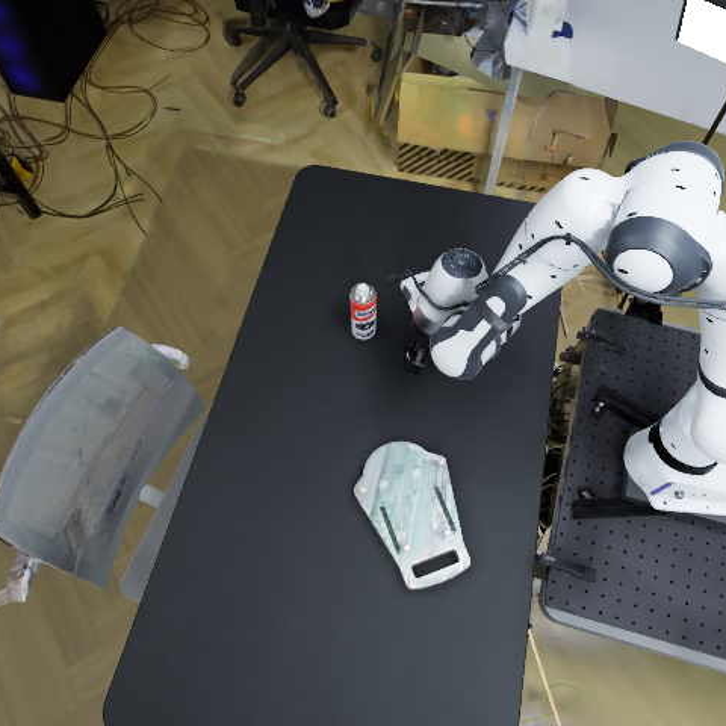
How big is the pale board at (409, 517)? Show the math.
Actual span ≈ 28.1 cm
Endpoints: (391, 443), (427, 588)
Span in pixels = √((427 - 391)² + (588 - 443)²) = 149 px
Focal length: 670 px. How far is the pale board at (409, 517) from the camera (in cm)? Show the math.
Depth = focal length · actual span / span in pixels = 670 · 28.1 / 149 = 126.4 cm
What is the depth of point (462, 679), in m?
1.160
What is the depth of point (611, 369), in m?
1.435
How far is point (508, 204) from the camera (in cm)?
166.7
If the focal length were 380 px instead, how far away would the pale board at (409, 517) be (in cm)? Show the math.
Depth = focal length · actual span / span in pixels = 380 · 28.1 / 149 = 71.7 cm
